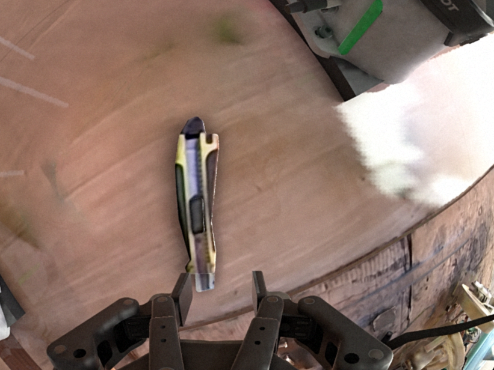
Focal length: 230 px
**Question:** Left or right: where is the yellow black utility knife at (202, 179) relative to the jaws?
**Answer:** left

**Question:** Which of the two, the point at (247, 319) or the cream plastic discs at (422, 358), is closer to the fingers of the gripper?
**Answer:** the point at (247, 319)

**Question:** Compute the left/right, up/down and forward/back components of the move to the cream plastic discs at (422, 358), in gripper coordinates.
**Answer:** right 30.9 cm; down 19.5 cm; forward 3.1 cm

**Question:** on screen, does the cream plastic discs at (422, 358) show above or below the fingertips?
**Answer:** below

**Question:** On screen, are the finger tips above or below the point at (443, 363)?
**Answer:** above

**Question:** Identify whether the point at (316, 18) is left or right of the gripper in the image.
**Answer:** right

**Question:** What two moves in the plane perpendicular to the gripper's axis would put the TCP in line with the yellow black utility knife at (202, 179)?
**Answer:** left 1.7 cm; up 7.3 cm

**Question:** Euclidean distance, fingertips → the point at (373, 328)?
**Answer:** approx. 23.1 cm

